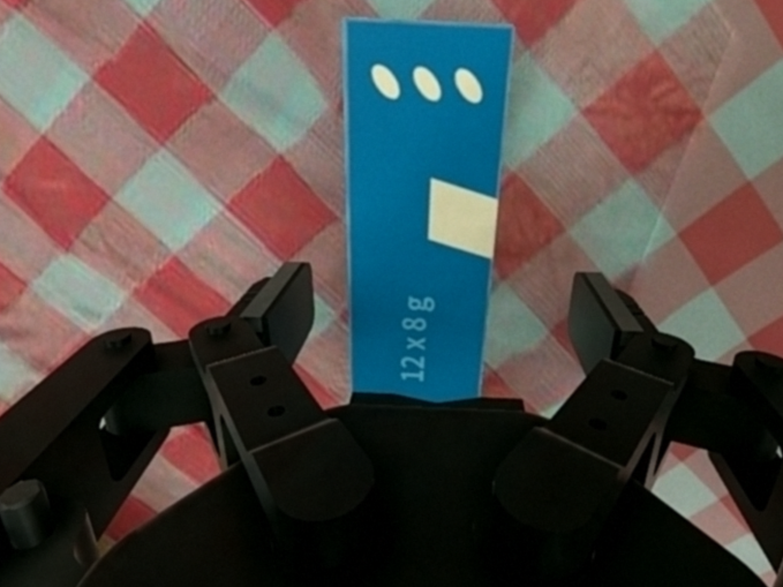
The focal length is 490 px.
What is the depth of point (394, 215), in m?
0.130
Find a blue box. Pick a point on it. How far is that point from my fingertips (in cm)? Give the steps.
Where the fingertips would meet: at (441, 290), depth: about 15.4 cm
Blue box: at (416, 82), depth: about 11.9 cm
Forward = object depth - fingertip depth = 11.9 - 15.4 = -3.5 cm
Right of the fingertips: about -0.6 cm
Down from the fingertips: about -5.3 cm
Straight-line distance = sqrt(forward^2 + right^2 + down^2) = sqrt((-3.5)^2 + (-0.6)^2 + (-5.3)^2) = 6.4 cm
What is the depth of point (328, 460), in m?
0.062
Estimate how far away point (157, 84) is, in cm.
17.8
